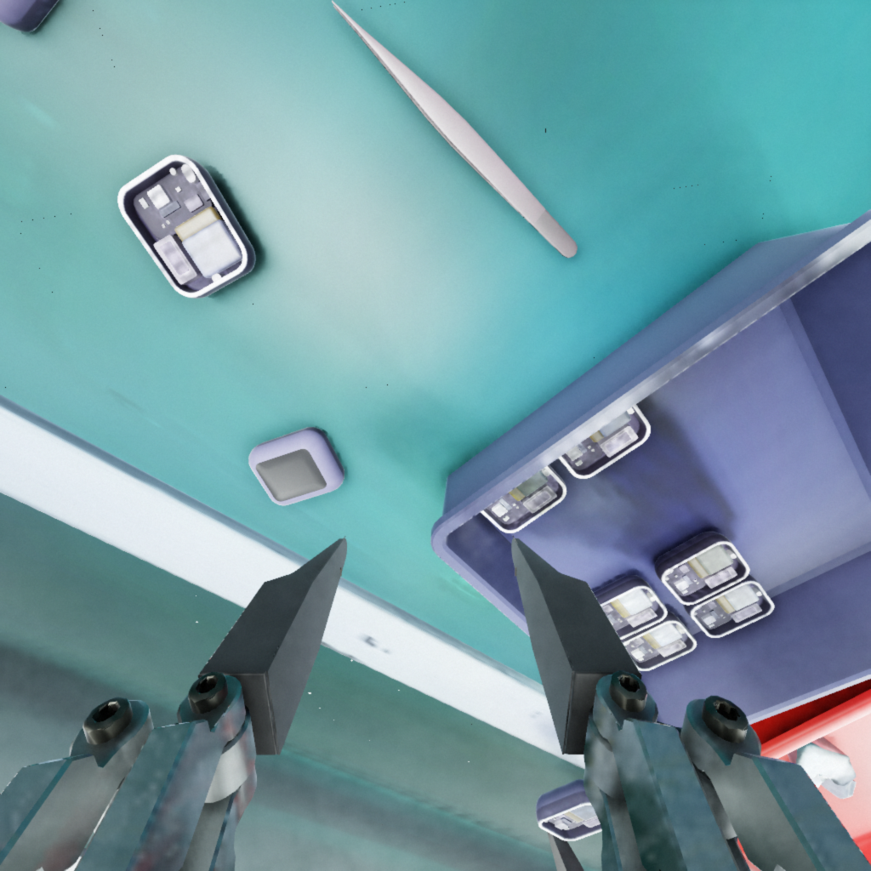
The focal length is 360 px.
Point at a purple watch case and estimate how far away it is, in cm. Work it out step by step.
Pixel: (298, 455)
Edge pixels: (258, 480), (335, 453)
Size in pixels = √((335 - 258)² + (480 - 453)²) = 82 px
True size ≈ 4.3 cm
Depth = focal length · true size / size in pixels = 360 · 4.3 / 82 = 18.9 cm
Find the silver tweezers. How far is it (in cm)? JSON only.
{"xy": [413, 85], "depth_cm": 13.0}
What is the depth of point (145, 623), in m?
0.26
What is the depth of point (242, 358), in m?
0.18
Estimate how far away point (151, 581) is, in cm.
23.9
